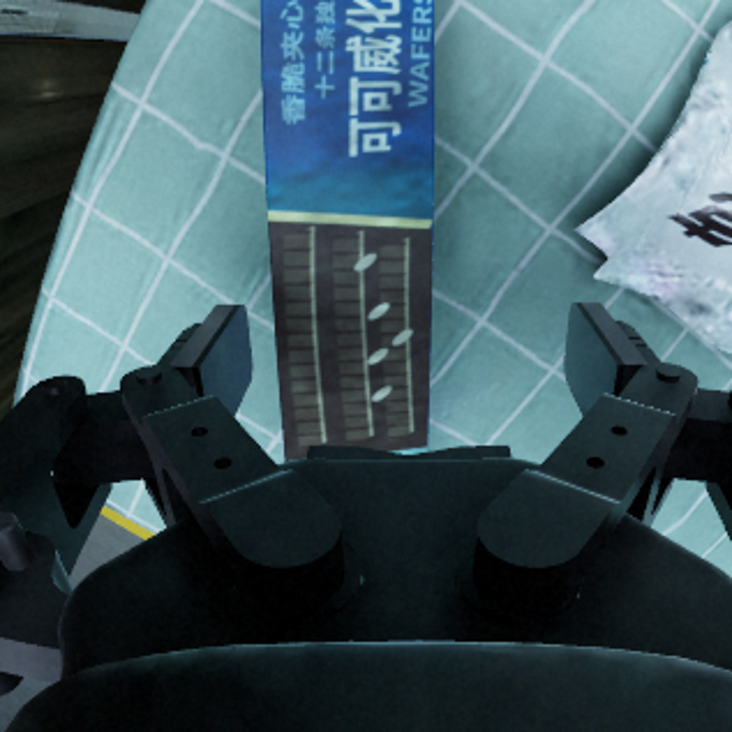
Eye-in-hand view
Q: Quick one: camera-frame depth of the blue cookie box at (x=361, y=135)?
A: 6 inches
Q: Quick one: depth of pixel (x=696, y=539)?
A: 11 inches
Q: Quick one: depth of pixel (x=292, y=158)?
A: 6 inches
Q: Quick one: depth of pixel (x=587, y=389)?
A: 5 inches
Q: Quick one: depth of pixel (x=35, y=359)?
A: 10 inches
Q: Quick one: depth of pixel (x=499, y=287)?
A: 9 inches
